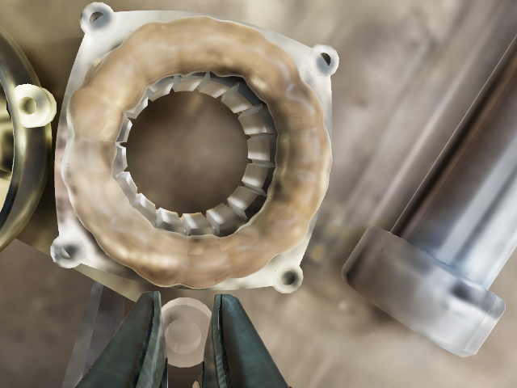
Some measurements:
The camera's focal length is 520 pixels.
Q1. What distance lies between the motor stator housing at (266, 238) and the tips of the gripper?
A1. approximately 4.8 centimetres

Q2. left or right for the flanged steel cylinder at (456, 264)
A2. right

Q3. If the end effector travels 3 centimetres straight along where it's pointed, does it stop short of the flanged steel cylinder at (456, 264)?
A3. yes

